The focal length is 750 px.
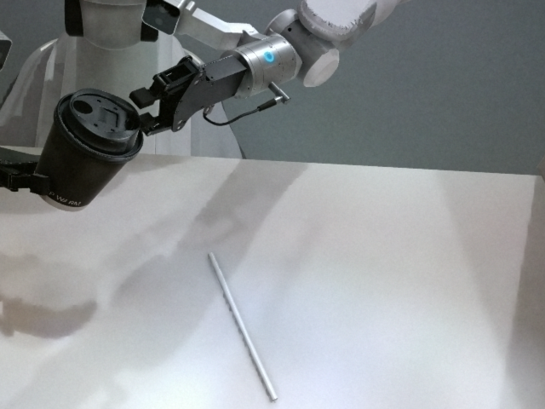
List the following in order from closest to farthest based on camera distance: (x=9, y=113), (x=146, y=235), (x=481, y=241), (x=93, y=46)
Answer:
(x=146, y=235) < (x=481, y=241) < (x=93, y=46) < (x=9, y=113)

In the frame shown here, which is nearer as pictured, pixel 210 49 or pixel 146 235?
pixel 146 235

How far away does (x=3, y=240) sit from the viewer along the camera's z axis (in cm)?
96.6

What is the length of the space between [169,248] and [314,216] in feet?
0.711

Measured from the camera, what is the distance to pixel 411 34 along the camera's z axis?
2361 mm

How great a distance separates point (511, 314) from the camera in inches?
41.16

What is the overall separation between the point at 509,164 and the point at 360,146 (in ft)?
1.421

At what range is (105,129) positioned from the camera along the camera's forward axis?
703mm

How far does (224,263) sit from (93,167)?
1.104 feet

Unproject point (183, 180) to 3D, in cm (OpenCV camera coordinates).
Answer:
(-12.7, -3.5, 107.2)

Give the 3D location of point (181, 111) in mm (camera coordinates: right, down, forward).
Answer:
(-96, -99, 793)

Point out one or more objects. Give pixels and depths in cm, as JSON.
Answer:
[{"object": "black cup lid", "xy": [117, 135], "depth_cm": 70.1}, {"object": "white straw", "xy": [229, 299], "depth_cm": 97.1}]

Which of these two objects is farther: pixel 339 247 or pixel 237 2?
pixel 237 2

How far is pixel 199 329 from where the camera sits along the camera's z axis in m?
0.947

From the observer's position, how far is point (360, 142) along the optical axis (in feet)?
6.776

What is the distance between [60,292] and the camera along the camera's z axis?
36.99 inches

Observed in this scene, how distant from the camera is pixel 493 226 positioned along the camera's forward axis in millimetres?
1129

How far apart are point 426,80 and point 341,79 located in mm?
265
